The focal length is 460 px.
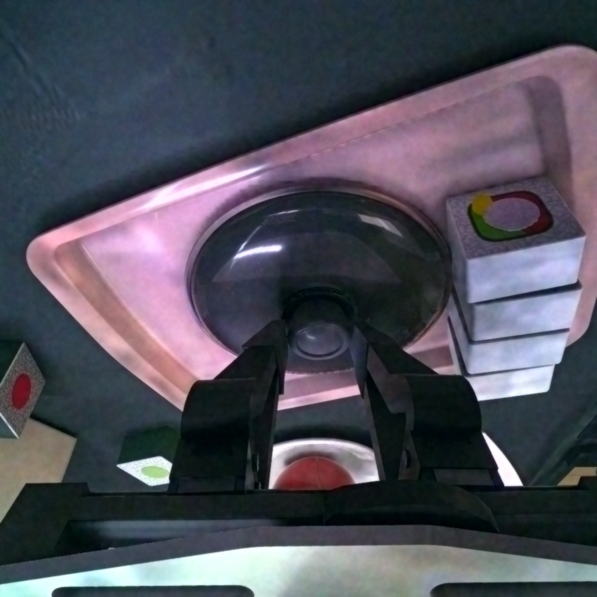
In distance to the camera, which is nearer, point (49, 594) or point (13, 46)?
point (49, 594)

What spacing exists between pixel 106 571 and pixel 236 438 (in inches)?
1.73

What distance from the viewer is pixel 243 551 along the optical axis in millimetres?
83

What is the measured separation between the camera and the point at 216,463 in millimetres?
115

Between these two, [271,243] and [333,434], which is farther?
[333,434]

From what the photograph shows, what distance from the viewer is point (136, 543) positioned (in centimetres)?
10.6

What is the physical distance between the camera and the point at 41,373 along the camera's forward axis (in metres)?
0.26

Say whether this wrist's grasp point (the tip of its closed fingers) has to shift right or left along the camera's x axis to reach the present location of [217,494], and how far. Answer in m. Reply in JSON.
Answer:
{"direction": "left", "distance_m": 0.028}

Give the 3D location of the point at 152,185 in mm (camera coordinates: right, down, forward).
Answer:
(-55, -43, 173)

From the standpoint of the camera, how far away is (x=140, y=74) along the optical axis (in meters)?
0.14

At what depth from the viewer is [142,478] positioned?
31.4 centimetres

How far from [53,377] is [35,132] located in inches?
6.14

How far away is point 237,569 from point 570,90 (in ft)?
0.51

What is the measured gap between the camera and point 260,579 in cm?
8.7

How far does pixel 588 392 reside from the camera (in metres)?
0.27

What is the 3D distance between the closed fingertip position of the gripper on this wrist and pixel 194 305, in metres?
0.06

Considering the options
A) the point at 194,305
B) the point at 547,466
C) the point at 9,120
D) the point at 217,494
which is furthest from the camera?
the point at 547,466

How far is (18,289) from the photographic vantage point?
8.38 inches

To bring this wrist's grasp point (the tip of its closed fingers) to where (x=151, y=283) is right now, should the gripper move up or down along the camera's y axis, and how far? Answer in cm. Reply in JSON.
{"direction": "up", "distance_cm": 2.1}

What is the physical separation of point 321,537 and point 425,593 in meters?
0.03

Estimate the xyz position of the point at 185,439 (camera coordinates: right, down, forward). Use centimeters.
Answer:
(-3.0, 3.8, 12.3)

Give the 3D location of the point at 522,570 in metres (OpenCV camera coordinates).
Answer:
(0.042, 0.051, 0.085)

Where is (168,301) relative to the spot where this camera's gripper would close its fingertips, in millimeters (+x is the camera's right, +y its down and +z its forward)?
(-70, -13, 16)

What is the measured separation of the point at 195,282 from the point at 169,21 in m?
0.10

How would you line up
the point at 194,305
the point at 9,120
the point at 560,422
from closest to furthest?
the point at 9,120 < the point at 194,305 < the point at 560,422

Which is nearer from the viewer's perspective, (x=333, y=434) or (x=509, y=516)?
(x=509, y=516)

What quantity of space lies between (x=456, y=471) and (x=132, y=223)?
14.6 cm
